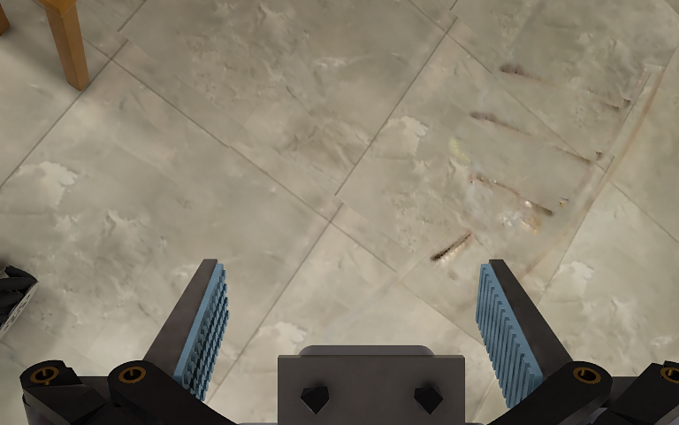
### The wooden chair located at (69, 41) and the spot at (3, 319): distance? Reply in plain English.
It comes to 49.8 cm.

### Okay, the spot at (305, 404) versus the wooden chair located at (69, 41): which one's closer to the camera? Reply in plain English.
The spot at (305, 404) is the nearer one.

### How much more distant from the viewpoint is the spot at (9, 280) than the spot at (563, 368)? Reply in plain English.
97.6 cm more distance.

### Which sits further from the lens, the spot at (164, 327) or the spot at (3, 319)? Reply in plain English.
The spot at (3, 319) is farther.

### The spot at (164, 327) from the spot at (505, 373), distance? Reply in plain English.
I get 9.6 cm.

### Order the spot at (188, 411) and the spot at (505, 373) by distance to the camera: which is closest? Reply in plain English.
The spot at (188, 411), it seems.

